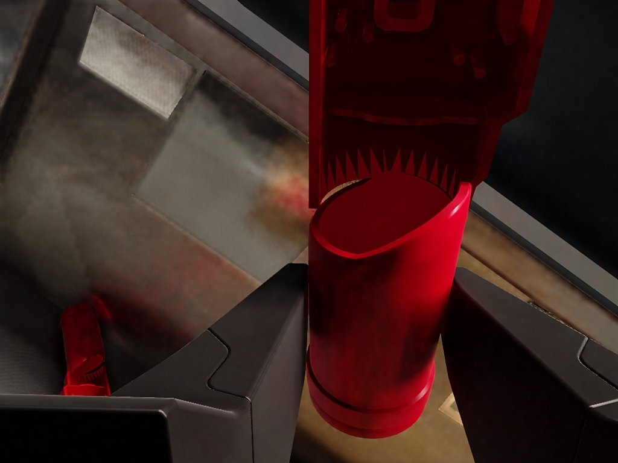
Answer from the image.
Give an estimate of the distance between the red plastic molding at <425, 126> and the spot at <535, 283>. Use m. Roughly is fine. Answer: 0.28
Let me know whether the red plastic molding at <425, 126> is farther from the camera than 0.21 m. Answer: no
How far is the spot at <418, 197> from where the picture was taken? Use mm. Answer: 104
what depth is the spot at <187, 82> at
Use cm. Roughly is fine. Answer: 36
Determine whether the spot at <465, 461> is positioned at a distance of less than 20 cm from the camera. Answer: no
